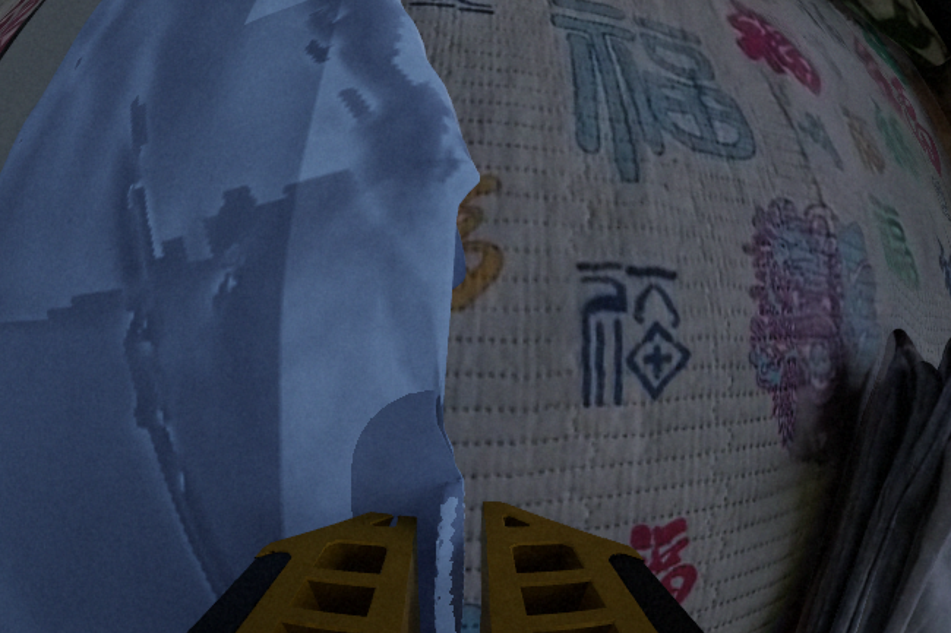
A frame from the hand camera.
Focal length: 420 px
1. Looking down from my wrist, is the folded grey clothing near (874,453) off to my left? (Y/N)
N.
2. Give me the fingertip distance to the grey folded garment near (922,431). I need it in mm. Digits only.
223
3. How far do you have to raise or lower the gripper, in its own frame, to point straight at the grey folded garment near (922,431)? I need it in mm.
down 15
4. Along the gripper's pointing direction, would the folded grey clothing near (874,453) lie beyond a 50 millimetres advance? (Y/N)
N.
